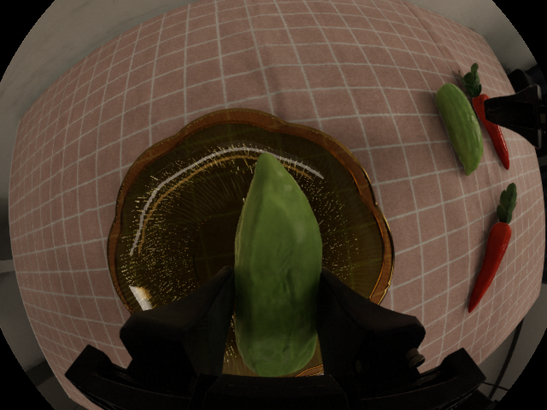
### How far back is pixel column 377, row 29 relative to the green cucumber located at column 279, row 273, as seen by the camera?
12.4 centimetres

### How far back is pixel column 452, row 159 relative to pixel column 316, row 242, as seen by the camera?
10.1 centimetres

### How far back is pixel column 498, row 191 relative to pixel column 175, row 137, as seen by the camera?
4.6 centimetres

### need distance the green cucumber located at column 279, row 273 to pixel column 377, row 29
37.0 centimetres

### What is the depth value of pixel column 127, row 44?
21.3 centimetres

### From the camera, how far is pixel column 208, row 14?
21.4 centimetres

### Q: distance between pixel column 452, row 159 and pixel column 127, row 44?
53.4 centimetres

